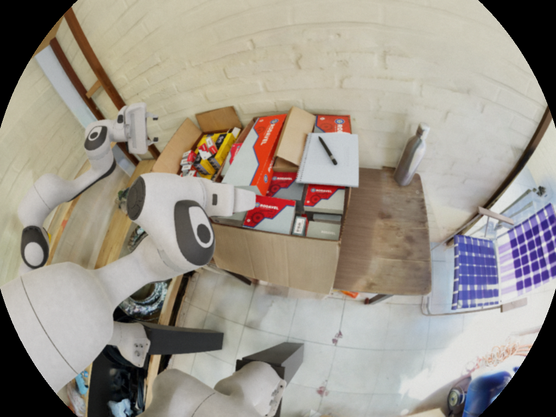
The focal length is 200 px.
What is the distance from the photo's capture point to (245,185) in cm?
52.0

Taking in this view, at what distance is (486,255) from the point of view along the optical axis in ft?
2.502

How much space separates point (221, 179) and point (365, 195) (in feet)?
1.903

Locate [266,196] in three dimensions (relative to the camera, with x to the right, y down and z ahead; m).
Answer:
(-0.032, -0.033, 0.538)

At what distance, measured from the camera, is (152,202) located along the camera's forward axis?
0.247m

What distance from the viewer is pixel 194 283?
154.8 centimetres

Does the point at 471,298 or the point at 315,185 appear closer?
the point at 315,185

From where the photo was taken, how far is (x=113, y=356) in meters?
0.862

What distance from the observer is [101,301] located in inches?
5.05

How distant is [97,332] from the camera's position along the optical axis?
101mm

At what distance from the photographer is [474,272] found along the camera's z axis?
732 mm

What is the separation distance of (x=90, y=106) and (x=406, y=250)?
1.872 meters

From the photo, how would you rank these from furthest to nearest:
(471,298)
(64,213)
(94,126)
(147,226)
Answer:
(471,298), (64,213), (94,126), (147,226)

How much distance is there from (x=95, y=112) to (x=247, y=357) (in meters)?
1.600

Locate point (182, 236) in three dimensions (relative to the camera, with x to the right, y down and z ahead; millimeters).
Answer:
(-140, 41, 266)

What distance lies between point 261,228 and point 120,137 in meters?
0.588

